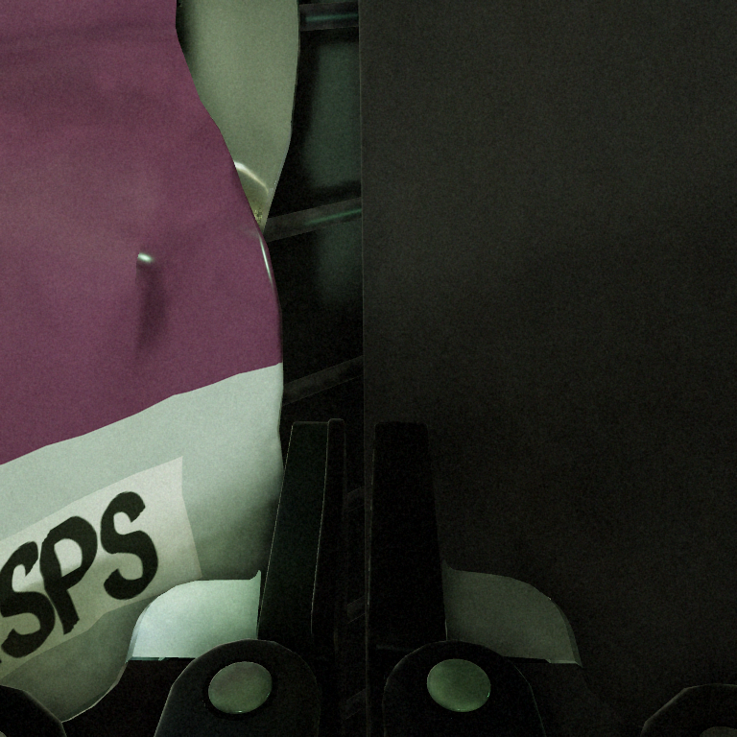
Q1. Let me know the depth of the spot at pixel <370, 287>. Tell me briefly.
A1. 12.3 centimeters.

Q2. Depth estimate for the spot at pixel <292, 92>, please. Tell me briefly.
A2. It's 10.5 centimeters away.

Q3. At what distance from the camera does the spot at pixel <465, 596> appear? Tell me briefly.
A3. That's 7.6 centimeters.

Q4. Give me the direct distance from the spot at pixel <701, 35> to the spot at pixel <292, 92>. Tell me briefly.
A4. It comes to 5.8 centimeters.

